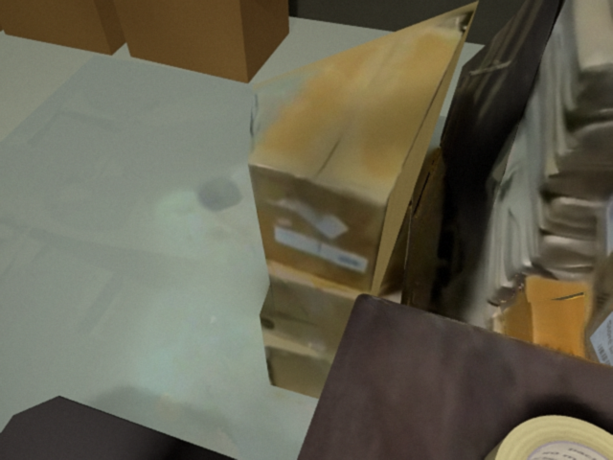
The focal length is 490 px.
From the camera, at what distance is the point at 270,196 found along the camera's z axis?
73.5 cm

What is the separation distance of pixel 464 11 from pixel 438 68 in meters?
0.223

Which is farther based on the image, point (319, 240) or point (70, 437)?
point (70, 437)

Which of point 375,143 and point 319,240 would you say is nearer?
point 375,143

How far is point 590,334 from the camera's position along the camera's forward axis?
75.4 centimetres

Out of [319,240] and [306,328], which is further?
[306,328]

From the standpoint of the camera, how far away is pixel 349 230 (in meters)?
0.722

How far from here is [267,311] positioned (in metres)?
0.999

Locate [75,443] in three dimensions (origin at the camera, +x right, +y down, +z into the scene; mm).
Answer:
(-438, 404, 927)

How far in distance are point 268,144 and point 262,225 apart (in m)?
0.140

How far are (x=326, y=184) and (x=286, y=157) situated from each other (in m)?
0.078

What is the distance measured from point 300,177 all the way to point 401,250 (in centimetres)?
47.5

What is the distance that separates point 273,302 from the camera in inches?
39.91

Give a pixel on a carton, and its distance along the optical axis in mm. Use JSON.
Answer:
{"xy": [307, 154], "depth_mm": 708}

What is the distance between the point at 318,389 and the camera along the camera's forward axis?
118.8cm

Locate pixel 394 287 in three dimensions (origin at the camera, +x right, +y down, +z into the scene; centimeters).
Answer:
(18.3, 11.9, 102.2)

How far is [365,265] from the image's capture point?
30.29 inches

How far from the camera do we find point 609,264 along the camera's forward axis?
2.462 ft
